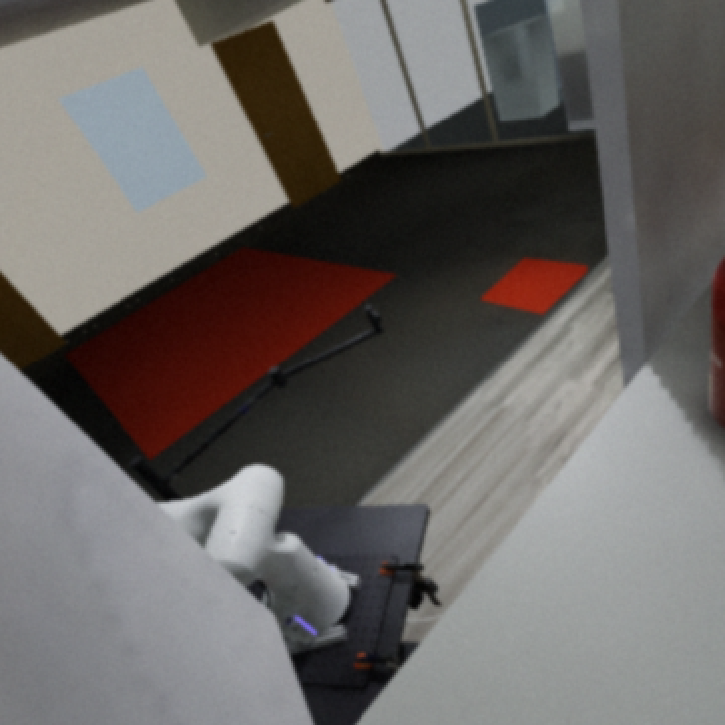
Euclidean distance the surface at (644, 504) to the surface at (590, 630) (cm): 6
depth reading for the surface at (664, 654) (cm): 16
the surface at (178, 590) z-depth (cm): 45
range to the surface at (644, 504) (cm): 20
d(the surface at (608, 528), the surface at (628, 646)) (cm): 5
